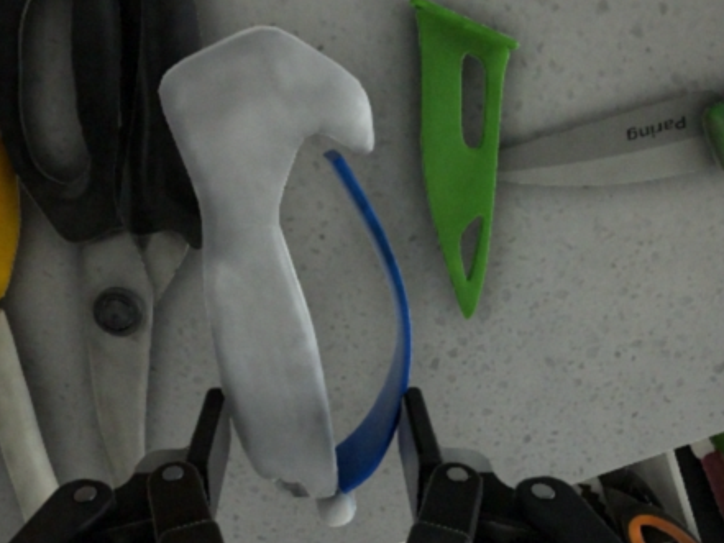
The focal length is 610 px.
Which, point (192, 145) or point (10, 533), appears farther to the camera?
point (10, 533)

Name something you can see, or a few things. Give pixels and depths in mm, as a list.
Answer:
- black-handled shears (115, 12): 181 mm
- green knife sheath (462, 171): 206 mm

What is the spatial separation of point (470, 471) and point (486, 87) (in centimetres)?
12.0

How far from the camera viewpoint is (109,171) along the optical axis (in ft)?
0.646

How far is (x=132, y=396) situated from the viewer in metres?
0.228

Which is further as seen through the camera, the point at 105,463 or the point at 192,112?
the point at 105,463

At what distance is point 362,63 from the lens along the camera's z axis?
20.3 centimetres

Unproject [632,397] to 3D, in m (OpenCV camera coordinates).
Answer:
(0.107, 0.050, 0.252)

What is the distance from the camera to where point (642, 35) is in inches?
8.13

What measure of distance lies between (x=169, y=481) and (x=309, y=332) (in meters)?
0.054

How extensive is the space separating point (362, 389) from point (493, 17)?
143 mm

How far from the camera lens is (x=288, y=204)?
0.710 feet

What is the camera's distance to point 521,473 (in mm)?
261

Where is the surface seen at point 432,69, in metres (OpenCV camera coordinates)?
(0.022, -0.065, 0.197)

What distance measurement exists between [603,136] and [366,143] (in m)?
0.102

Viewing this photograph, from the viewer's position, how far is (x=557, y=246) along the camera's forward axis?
0.229m

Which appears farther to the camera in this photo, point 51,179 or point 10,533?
point 10,533

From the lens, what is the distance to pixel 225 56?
0.453 ft
